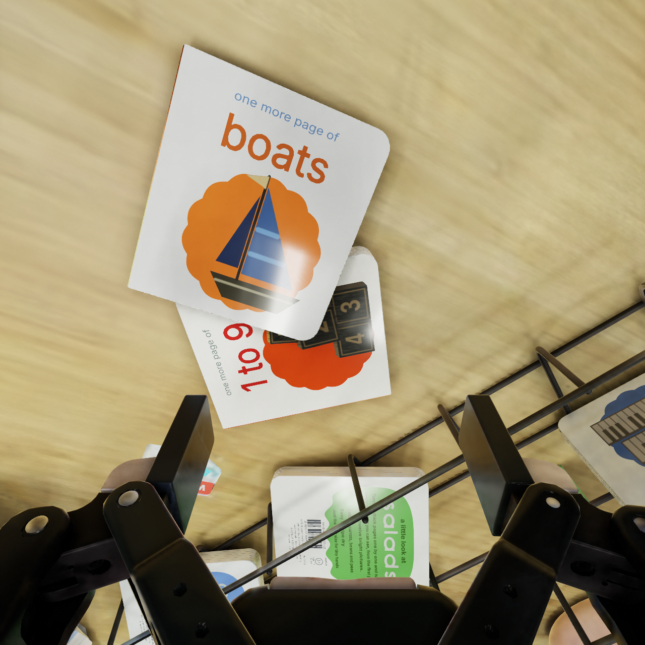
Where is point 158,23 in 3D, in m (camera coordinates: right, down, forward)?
(-0.062, -0.113, 0.159)

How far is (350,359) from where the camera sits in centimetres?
22.8

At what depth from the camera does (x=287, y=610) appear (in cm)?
8.0

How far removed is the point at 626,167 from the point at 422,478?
0.617ft

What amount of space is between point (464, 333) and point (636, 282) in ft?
0.335

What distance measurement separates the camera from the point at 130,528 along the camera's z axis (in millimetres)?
92

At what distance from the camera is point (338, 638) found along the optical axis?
76mm

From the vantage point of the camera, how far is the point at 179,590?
78 millimetres

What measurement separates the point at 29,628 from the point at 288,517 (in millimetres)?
194

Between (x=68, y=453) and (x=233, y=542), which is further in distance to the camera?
(x=233, y=542)

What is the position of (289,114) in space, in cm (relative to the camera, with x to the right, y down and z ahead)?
(-1.3, -8.2, 16.5)

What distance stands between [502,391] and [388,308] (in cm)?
10.2

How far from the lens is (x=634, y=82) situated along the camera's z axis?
0.619 feet

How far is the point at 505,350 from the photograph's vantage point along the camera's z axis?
0.254 metres

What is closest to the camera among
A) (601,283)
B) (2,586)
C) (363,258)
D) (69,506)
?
(2,586)

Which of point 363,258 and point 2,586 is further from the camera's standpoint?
point 363,258

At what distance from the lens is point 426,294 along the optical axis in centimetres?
22.9

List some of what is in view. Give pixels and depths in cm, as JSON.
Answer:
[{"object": "white book", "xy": [251, 193], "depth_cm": 17.4}, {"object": "black rack", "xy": [442, 469], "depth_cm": 22.0}]
